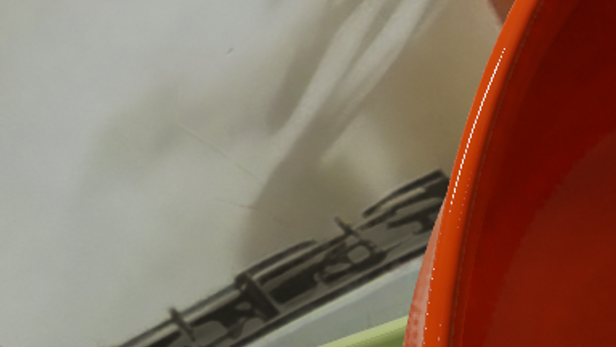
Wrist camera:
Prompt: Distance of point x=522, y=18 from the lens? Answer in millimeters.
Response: roughly 90 millimeters

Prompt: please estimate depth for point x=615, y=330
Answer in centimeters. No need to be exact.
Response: roughly 15 centimeters

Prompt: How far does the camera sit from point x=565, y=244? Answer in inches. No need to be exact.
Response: roughly 6 inches

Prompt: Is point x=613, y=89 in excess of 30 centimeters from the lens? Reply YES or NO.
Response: NO

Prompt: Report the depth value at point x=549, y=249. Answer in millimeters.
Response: roughly 141 millimeters

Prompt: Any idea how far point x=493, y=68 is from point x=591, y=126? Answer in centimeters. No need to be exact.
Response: roughly 6 centimeters

